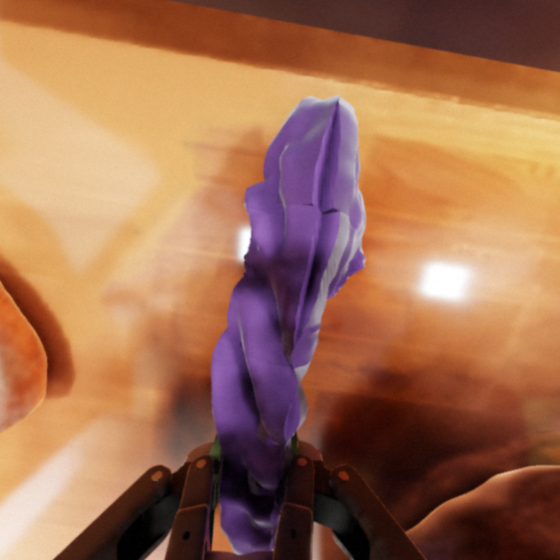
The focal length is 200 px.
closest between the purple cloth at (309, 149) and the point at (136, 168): The purple cloth at (309, 149)
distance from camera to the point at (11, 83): 0.14 metres
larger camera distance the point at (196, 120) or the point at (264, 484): The point at (196, 120)
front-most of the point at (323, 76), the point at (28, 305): The point at (323, 76)
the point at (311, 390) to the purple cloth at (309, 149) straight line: 0.17 metres
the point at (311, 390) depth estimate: 0.17 metres
